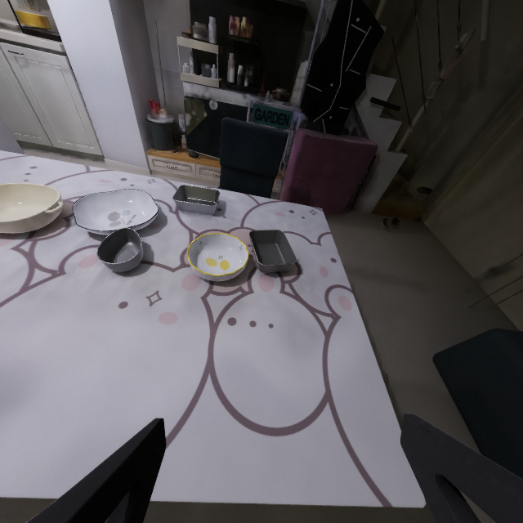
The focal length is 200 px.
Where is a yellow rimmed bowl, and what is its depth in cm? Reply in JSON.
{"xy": [209, 257], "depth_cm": 51.2}
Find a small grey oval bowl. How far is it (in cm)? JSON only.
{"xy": [125, 254], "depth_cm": 47.8}
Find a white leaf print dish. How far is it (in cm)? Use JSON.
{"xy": [91, 209], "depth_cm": 54.7}
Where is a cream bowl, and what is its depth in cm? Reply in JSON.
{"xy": [24, 203], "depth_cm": 53.1}
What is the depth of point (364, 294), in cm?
150.3
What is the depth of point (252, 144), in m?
1.17
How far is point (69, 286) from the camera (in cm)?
40.2
